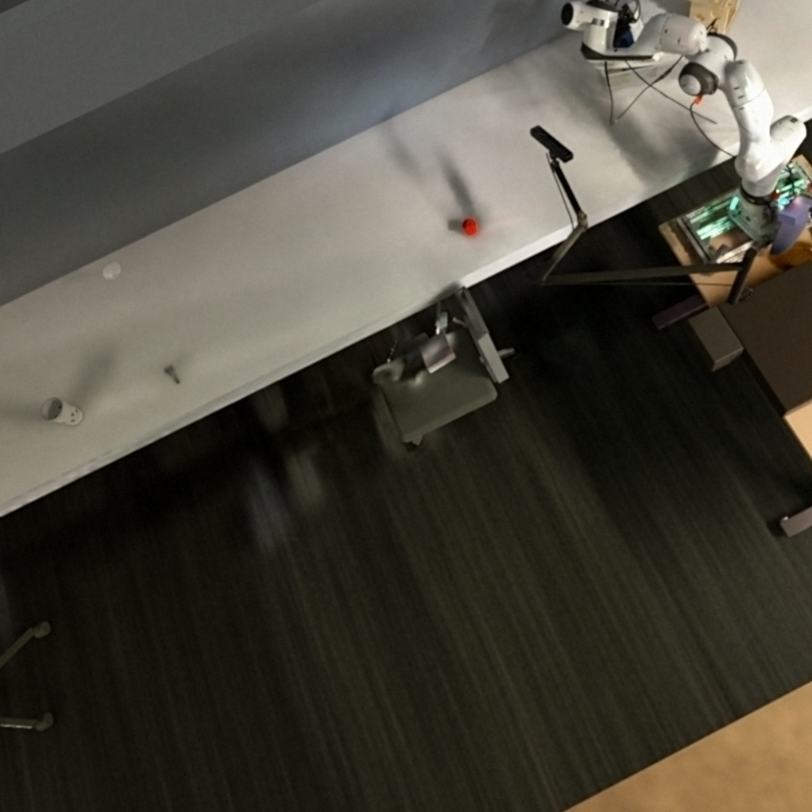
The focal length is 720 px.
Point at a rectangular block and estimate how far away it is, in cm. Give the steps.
Position in the image: (705, 329)
Edges: (698, 313), (729, 362)
Size in pixels = √((729 − 698)² + (362 − 313)²) = 58 px
Physical size ≈ 19.4 cm
Depth = focal length × physical size ÷ size in pixels = 720 × 19.4 ÷ 58 = 240.8 cm
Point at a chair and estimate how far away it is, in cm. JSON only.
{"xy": [410, 385], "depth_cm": 281.7}
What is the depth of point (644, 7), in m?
2.845
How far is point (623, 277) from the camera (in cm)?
221.1
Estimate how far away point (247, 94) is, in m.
2.428
